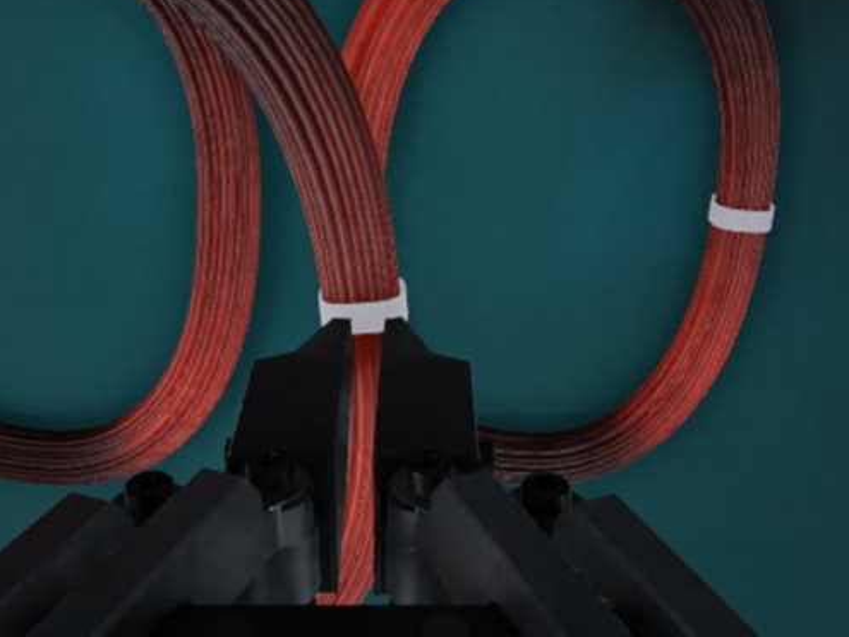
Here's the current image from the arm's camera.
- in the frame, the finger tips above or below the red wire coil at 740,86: below
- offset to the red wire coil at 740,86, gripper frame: right 8.0 cm; up 1.9 cm; forward 7.7 cm
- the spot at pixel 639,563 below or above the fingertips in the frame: below
